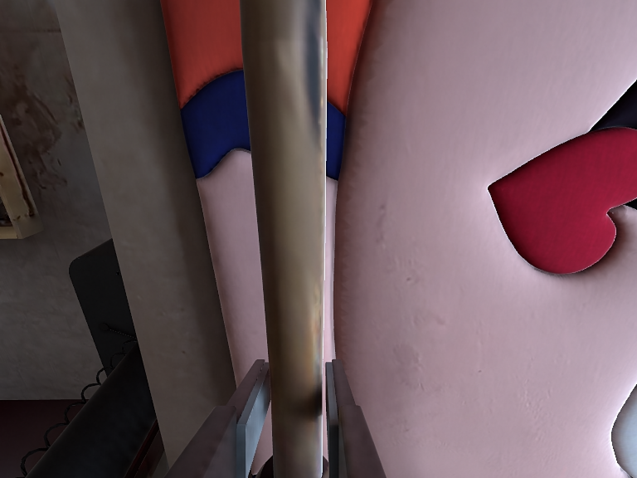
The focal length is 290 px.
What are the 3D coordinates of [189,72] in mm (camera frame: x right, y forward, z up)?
(-64, 145, 82)

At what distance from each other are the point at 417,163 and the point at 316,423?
0.132 metres

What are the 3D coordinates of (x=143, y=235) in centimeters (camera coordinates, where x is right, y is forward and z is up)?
(-11.9, 20.0, 0.3)

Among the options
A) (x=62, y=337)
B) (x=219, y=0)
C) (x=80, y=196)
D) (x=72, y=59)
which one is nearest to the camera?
(x=219, y=0)

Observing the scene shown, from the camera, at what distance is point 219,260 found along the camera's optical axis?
0.180m

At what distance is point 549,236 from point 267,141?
7.09 inches

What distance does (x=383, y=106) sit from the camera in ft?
0.478

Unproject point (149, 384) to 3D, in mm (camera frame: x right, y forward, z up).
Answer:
(-145, 251, -125)

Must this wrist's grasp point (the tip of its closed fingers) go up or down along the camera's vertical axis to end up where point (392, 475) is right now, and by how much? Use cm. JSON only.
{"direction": "down", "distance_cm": 13.7}

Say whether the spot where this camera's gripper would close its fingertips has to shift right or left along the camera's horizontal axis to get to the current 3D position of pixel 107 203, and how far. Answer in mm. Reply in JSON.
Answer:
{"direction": "left", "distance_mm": 129}

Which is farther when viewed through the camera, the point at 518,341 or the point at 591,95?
the point at 518,341

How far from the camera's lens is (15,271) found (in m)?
1.349

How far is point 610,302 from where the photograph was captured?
0.189 meters

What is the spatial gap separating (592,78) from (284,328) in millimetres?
185

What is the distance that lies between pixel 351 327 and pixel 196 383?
0.152 metres

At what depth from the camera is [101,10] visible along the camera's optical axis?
15.3 cm

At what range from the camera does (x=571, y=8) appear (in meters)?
0.129

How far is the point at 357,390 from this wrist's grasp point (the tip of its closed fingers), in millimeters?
99

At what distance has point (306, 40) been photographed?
74mm

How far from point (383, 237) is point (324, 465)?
12.1cm

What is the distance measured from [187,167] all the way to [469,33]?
0.542ft

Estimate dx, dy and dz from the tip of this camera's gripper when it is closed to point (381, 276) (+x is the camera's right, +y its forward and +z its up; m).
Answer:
(0.048, 0.041, 0.043)

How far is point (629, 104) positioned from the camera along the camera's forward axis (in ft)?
0.494

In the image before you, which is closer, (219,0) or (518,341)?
(219,0)

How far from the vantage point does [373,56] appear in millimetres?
140

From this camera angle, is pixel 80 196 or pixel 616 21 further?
pixel 80 196

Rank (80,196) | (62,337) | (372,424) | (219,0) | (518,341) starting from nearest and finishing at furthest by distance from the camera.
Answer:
1. (219,0)
2. (518,341)
3. (372,424)
4. (80,196)
5. (62,337)
